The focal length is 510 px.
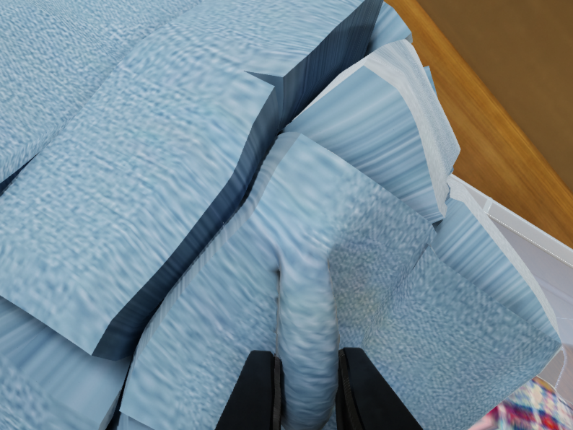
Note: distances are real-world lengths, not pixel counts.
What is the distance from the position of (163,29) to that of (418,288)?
8.8 cm

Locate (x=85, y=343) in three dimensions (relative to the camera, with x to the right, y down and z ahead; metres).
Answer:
(-0.036, 0.023, 0.090)

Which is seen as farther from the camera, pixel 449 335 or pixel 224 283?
pixel 449 335

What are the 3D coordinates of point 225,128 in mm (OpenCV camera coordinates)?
(-12, -17, 99)

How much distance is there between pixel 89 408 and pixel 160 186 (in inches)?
1.76

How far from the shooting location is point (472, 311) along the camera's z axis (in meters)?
0.11

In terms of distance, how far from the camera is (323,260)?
0.274ft

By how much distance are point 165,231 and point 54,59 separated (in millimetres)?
62

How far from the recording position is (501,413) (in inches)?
11.27

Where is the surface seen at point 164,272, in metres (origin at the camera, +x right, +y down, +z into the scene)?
(-0.023, 0.011, 0.096)

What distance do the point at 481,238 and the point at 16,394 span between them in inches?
4.11

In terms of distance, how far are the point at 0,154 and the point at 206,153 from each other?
1.74 inches

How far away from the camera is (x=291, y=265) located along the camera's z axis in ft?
0.27

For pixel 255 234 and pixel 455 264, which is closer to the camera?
pixel 255 234

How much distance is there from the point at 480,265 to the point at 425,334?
0.02 meters

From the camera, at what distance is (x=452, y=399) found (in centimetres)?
12.2

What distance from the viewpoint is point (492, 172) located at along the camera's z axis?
42.4cm

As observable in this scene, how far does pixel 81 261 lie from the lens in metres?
0.09

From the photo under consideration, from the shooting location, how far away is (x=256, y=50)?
0.12 meters

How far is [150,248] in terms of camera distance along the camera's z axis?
0.09 metres

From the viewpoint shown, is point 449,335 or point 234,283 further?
point 449,335
